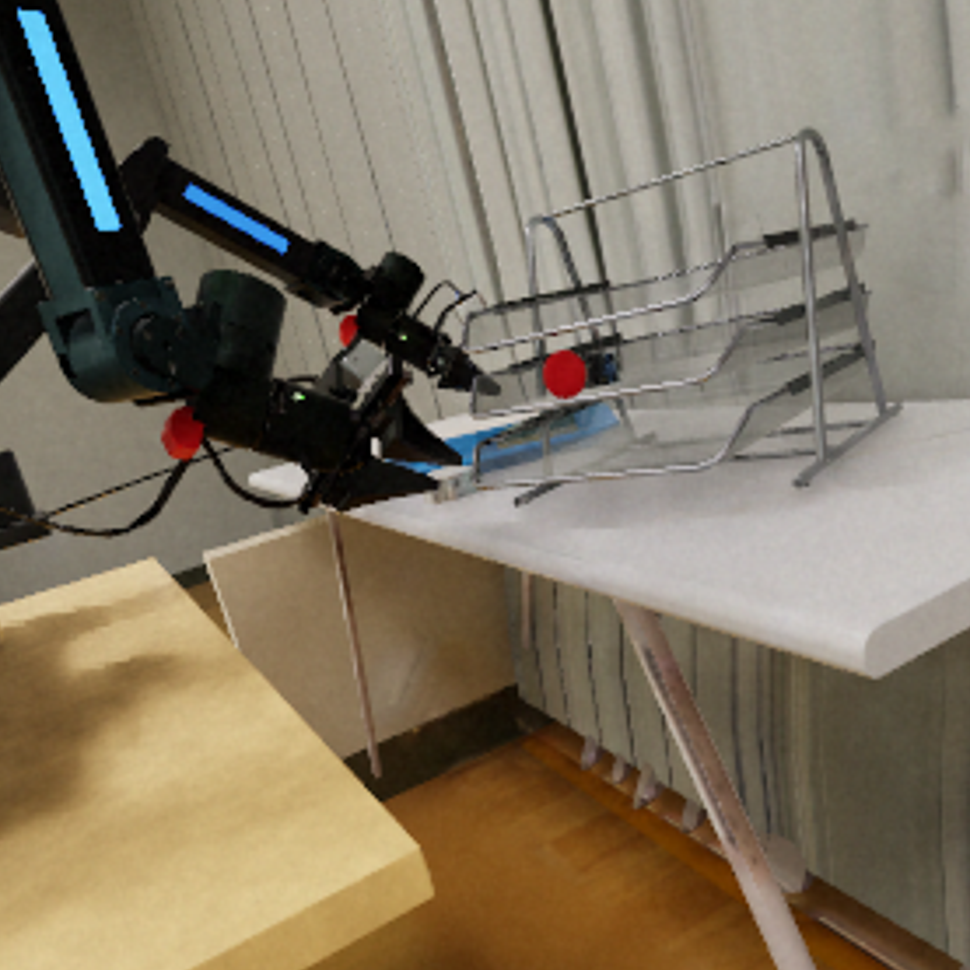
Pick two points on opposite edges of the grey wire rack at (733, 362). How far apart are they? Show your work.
Actual size ≈ 32.7 cm
Edges: (508, 365), (868, 295)
Size in the image = √((868 - 508)² + (365 - 295)²) = 367 px
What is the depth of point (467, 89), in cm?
145.1
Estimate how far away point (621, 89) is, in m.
1.12
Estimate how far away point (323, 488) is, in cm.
70.2
